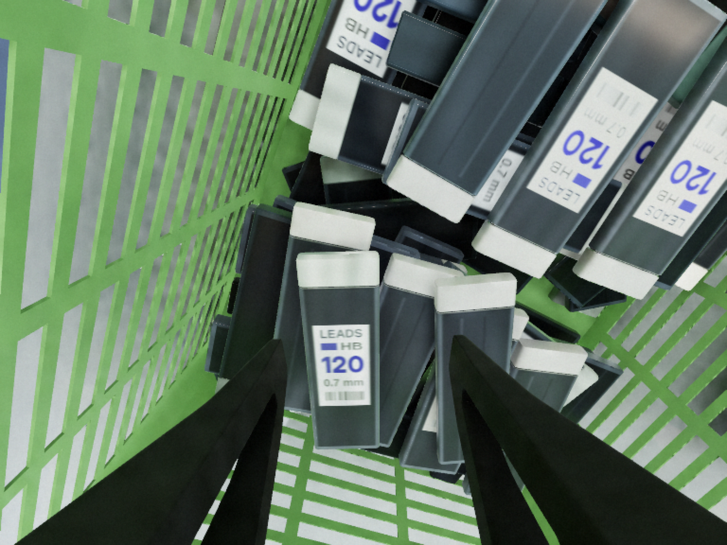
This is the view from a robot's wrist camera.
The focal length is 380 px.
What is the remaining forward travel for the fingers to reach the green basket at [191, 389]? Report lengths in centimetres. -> 6.7 centimeters
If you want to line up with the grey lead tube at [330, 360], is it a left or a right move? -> left
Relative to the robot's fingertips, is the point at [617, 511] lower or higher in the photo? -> lower
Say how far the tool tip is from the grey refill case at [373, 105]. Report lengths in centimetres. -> 9.2 centimeters
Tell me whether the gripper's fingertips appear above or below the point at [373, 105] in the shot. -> below
